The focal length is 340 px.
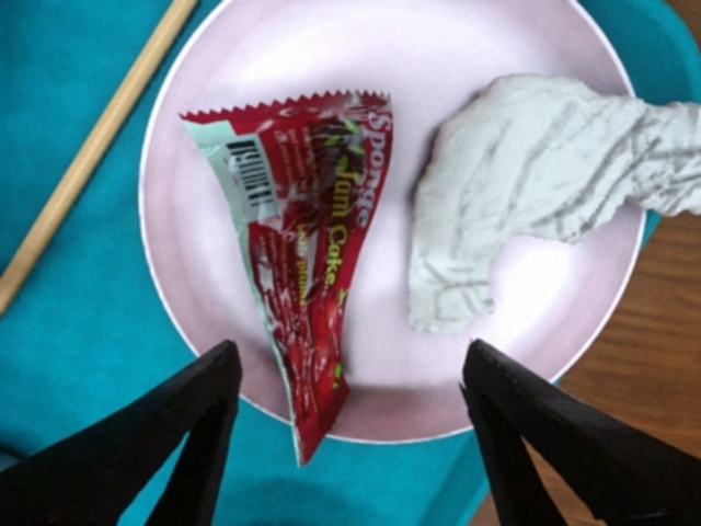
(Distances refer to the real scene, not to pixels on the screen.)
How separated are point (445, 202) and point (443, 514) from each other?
6.53 inches

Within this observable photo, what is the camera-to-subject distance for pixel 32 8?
5.05 inches

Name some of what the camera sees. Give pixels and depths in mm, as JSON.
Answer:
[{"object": "white crumpled tissue", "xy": [483, 194], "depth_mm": 118}, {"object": "wooden chopstick", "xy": [70, 182], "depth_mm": 137}, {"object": "red snack wrapper", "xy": [301, 232], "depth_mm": 125}]

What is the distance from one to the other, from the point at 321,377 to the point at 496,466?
0.073 meters

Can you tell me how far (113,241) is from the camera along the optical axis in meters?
0.150

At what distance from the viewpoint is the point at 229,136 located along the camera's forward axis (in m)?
0.117

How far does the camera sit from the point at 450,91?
0.133m

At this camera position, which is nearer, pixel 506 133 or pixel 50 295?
pixel 506 133

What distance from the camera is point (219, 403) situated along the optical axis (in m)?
0.087

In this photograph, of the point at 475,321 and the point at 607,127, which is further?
the point at 475,321

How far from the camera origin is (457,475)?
7.04 inches

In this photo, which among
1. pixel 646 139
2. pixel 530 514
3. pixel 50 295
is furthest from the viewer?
pixel 50 295

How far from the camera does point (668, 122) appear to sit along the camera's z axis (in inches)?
4.24

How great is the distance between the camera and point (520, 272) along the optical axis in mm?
152

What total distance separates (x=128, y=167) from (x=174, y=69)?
52 millimetres

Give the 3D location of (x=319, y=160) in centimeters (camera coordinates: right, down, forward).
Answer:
(-1.1, -3.6, 11.9)

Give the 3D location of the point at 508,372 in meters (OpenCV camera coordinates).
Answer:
(0.035, 0.024, 0.076)

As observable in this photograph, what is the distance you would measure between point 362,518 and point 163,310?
15.5 centimetres
